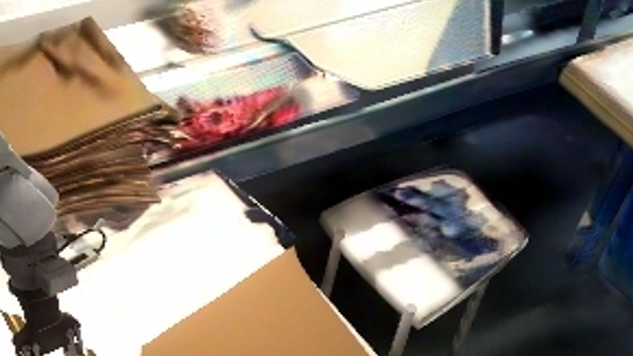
Estimate how far the surface at (193, 123) lies from the surface at (27, 260) in the physical scene. Report lengths in cm. Digits only.
Answer: 80
Report the point-to-point distance between the surface at (70, 217) and the surface at (66, 53). Report lengths in cm. Digits only.
Answer: 30
What depth would a depth sensor at the camera report for the surface at (193, 123) in cm? Digits only.
Answer: 205
dist the surface at (158, 250) to the surface at (16, 92) in cm? Digits only.
Answer: 36
Which lies at a shorter distance from the camera: the surface at (27, 260) or the surface at (81, 309)?
Answer: surface at (27, 260)
Depth to the surface at (66, 53), please. Report lengths in cm. Digits only.
Answer: 183
Find out if the surface at (158, 250) is farther than 300 centimeters from the camera
(yes/no)
Answer: no
